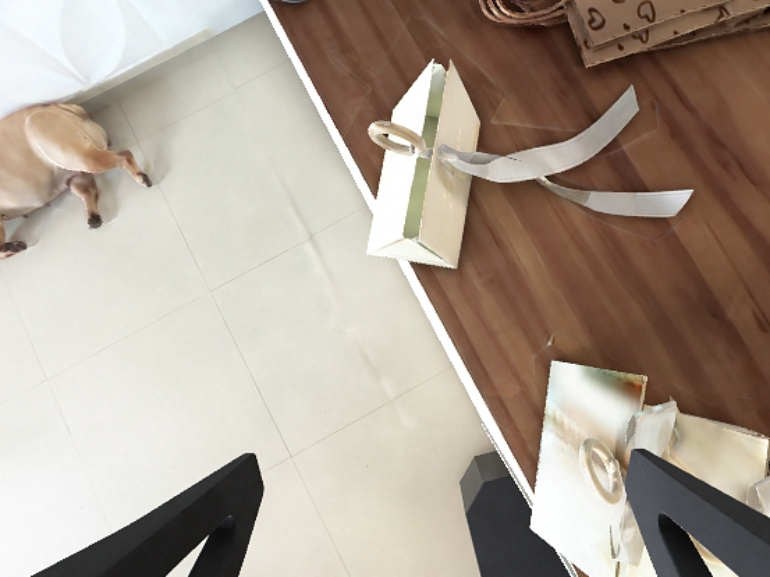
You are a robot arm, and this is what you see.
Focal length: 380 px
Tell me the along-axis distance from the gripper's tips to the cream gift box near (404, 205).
17.8 centimeters
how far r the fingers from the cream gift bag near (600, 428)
19.0 centimeters
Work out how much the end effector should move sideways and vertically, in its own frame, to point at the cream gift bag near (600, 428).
11.0 centimeters right, 9.1 centimeters down
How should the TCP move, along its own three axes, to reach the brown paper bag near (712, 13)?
22.8 centimeters right, 18.5 centimeters up, 30.6 centimeters forward
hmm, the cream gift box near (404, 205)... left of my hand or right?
left
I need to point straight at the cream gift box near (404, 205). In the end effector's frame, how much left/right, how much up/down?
2.1 centimeters left, 4.6 centimeters up
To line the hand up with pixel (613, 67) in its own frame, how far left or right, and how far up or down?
15.3 centimeters right, 14.6 centimeters up
